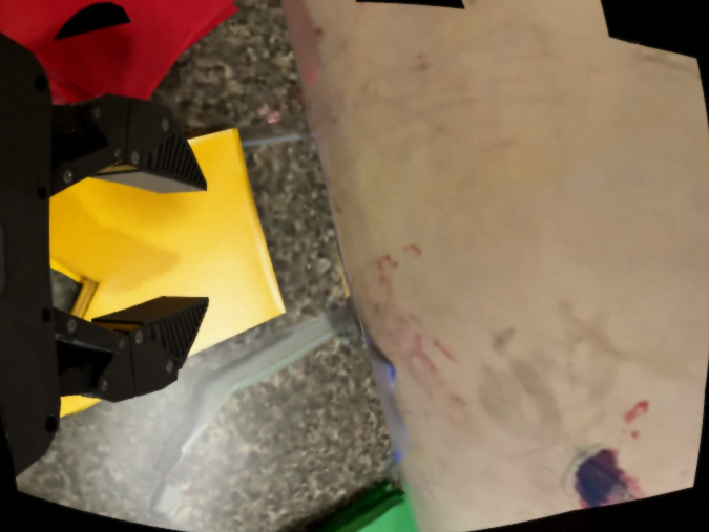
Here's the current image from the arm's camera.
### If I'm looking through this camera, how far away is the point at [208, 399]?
The distance from the camera to the point at [208, 399] is 28.2 centimeters.

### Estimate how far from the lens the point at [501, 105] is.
Looking through the camera, the point at [501, 105] is about 17.3 centimeters away.

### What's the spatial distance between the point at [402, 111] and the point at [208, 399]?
Measured in 3D, the distance from the point at [402, 111] to the point at [208, 399] is 24.0 centimeters.

